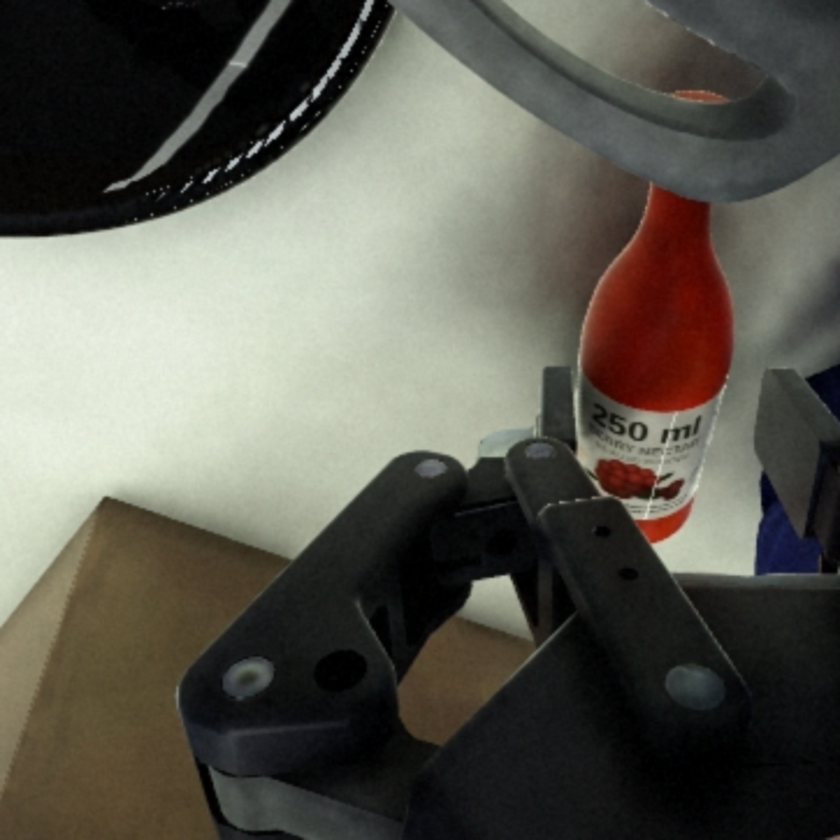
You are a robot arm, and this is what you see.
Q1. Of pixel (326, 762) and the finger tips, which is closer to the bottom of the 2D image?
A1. pixel (326, 762)

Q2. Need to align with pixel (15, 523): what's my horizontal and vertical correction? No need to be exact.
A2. 7 inches to the left; 2 inches down

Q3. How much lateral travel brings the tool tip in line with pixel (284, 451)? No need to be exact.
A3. 4 inches to the left

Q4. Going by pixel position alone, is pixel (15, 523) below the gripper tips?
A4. yes

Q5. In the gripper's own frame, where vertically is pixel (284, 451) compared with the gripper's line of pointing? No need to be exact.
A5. 1 inch down

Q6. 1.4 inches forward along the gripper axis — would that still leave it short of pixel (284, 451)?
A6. no

